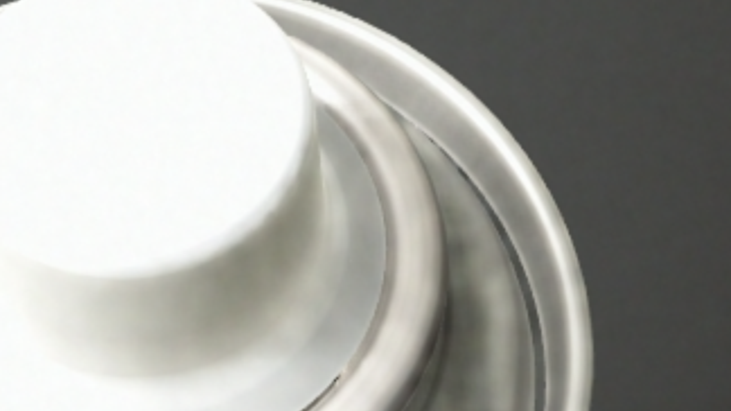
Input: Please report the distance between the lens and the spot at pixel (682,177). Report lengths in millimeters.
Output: 287 mm.
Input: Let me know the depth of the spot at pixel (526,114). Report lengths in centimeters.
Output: 29.2 cm.
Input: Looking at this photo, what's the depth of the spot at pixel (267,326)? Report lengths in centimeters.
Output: 9.7 cm.
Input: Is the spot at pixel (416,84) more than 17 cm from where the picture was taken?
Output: No.
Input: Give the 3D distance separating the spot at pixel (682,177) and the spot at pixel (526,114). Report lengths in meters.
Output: 0.025 m.
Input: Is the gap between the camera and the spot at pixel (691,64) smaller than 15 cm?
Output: No.
